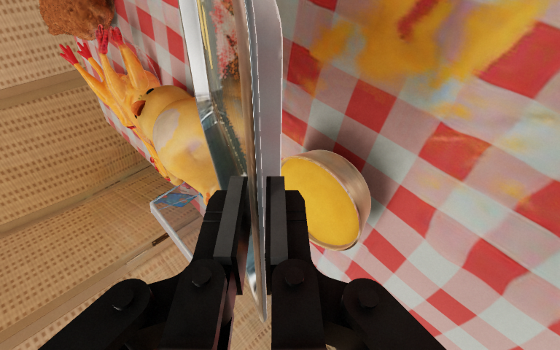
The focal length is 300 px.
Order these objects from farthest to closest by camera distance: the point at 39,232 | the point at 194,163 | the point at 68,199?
the point at 68,199, the point at 39,232, the point at 194,163

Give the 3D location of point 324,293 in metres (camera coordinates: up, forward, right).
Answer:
(-0.032, 0.081, 0.012)

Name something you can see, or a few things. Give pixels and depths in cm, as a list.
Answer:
- beige bowl [361, 201]: 28.4 cm

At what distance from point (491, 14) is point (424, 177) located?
0.444 ft

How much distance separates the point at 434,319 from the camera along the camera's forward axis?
1.179 feet

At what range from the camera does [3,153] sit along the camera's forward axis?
0.980 m

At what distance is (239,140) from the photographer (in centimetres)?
20.3

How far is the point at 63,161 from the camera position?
3.530ft

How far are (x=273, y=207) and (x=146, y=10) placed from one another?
506 mm

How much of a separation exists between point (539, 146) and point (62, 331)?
269 millimetres

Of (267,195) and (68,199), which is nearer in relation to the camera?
(267,195)

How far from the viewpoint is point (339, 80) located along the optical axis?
0.952 ft

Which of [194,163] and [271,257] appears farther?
[194,163]

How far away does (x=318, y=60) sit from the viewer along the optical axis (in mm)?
296

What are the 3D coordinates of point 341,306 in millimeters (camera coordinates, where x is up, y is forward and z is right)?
(-33, 77, 16)

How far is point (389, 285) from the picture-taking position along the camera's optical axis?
38.6cm

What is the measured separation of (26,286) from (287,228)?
107.0 cm

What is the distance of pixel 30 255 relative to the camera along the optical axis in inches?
36.67
